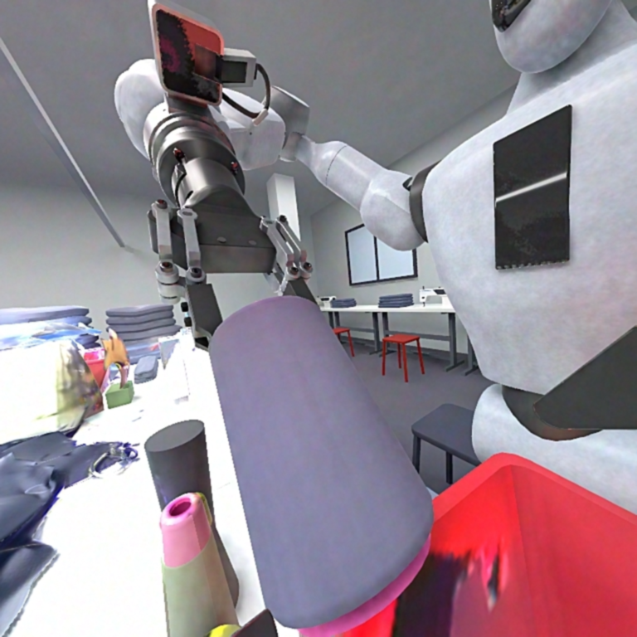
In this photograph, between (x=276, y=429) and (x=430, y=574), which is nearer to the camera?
(x=276, y=429)

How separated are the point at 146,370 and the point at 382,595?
124.1cm

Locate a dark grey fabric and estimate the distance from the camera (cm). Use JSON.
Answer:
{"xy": [81, 459], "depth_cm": 47.1}

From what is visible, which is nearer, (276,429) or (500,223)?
(276,429)

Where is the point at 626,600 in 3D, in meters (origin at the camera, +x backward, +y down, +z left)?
(-0.147, 0.181, -0.198)

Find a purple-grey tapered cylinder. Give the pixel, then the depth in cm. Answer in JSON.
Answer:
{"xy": [332, 442], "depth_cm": 7.3}

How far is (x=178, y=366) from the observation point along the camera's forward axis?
2.419 ft

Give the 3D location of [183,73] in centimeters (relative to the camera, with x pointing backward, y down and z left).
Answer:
(-16.5, -17.6, 9.7)

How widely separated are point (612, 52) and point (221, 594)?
0.628 meters

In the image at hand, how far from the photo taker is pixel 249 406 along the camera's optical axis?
8.2 cm

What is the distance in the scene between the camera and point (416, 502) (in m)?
0.072

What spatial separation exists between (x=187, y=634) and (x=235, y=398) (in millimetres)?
199

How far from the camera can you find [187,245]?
0.402 ft

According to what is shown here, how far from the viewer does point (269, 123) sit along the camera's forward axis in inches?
13.20

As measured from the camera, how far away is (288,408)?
0.078m

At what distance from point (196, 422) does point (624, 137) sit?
1.638 ft

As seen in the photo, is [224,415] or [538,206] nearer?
[224,415]

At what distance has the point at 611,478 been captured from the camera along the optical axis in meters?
0.250

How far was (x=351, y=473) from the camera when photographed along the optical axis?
6.9cm
